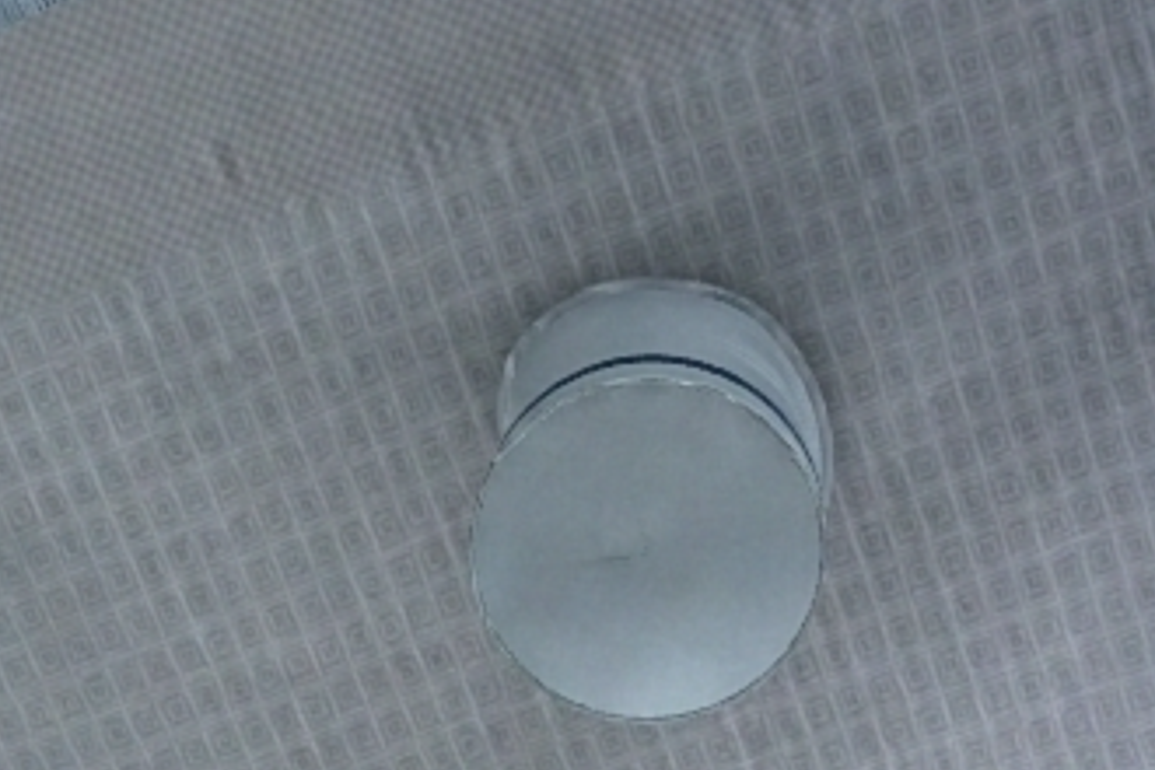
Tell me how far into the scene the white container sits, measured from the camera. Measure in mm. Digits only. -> 142
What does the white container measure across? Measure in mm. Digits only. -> 49
